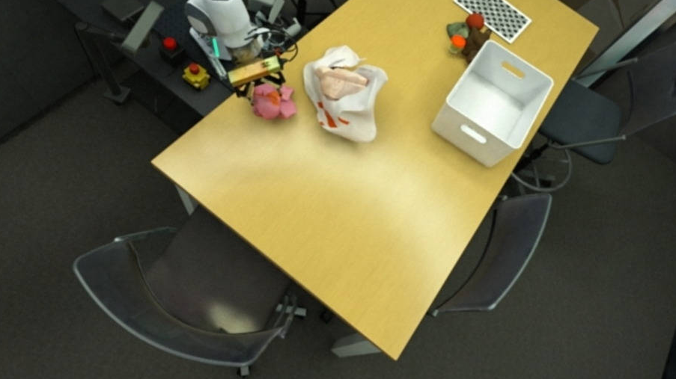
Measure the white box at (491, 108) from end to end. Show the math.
Actual size ≈ 41.1 cm
Endpoints: (464, 151), (523, 60)
Apparent size = √((523 - 464)² + (151 - 60)²) = 108 px
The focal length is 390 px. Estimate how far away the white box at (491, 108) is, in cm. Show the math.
Depth = focal length · actual size / apparent size = 390 · 41.1 / 108 = 148.4 cm
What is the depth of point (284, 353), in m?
1.969
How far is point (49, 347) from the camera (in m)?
1.782
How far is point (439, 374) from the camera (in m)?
2.080
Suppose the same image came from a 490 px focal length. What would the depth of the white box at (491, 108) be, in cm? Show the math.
Depth = focal length · actual size / apparent size = 490 · 41.1 / 108 = 186.5 cm
